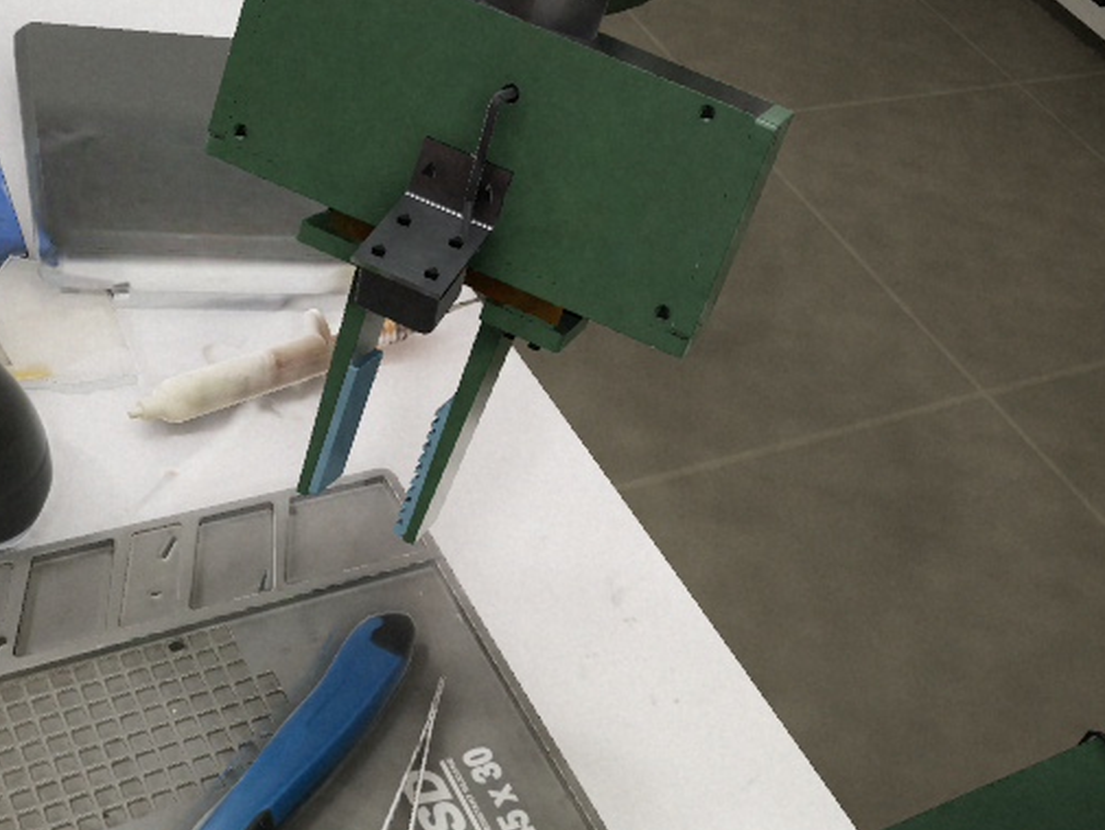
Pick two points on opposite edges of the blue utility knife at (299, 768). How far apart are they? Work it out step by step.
Physical size ≈ 2.3 cm
Edge pixels: (267, 742), (321, 786)
Size in pixels = √((321 − 267)² + (786 − 742)²) = 70 px
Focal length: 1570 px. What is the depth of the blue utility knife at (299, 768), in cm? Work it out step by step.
Distance from the camera = focal length × physical size ÷ size in pixels = 1570 × 2.3 ÷ 70 = 51.6 cm
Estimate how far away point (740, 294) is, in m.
2.008
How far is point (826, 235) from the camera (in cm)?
215.0
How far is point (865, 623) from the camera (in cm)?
164.7
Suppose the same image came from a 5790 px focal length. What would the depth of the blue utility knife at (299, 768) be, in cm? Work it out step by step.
Distance from the camera = focal length × physical size ÷ size in pixels = 5790 × 2.3 ÷ 70 = 190.2 cm
